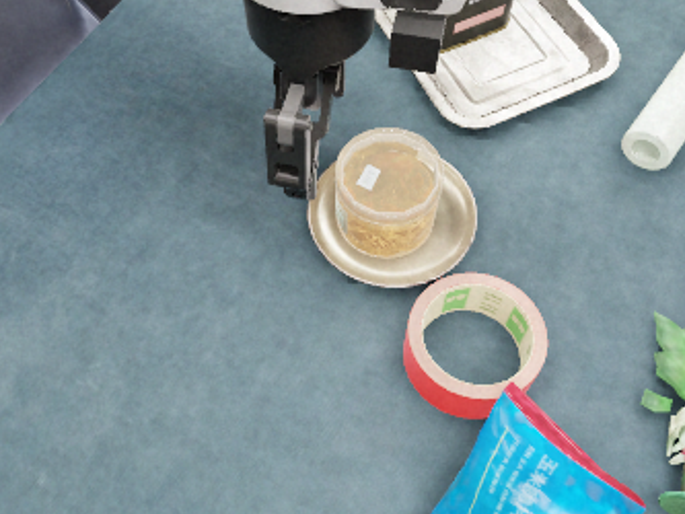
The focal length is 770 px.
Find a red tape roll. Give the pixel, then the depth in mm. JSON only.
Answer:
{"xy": [482, 286], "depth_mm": 579}

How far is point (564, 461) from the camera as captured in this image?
1.635ft

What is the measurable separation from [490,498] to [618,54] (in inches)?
17.48

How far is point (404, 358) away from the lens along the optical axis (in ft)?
1.942

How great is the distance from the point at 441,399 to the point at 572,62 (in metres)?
0.371

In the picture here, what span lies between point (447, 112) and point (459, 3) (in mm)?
316

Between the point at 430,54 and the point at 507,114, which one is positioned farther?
the point at 507,114

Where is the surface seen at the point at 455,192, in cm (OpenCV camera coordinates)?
(9.7, -5.6, 66.5)

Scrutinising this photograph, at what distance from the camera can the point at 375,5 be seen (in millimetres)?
385

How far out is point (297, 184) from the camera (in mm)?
469

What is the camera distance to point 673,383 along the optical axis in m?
0.577

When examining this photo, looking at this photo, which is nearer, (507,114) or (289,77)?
(289,77)

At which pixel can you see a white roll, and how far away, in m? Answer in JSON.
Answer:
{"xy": [659, 126], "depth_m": 0.651}

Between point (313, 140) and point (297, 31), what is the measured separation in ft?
0.275

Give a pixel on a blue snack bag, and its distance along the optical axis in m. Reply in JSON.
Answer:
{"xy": [552, 488], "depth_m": 0.488}

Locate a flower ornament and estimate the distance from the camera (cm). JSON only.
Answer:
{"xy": [681, 369], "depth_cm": 58.3}

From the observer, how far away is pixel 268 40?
0.422m

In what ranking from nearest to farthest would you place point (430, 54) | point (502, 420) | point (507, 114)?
1. point (430, 54)
2. point (502, 420)
3. point (507, 114)

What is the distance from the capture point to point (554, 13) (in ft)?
2.515

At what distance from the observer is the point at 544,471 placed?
0.494m

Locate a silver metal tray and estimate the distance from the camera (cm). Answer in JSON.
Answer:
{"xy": [574, 62], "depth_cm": 74.0}

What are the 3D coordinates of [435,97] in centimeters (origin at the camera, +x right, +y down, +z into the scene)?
(8.4, -14.4, 69.9)
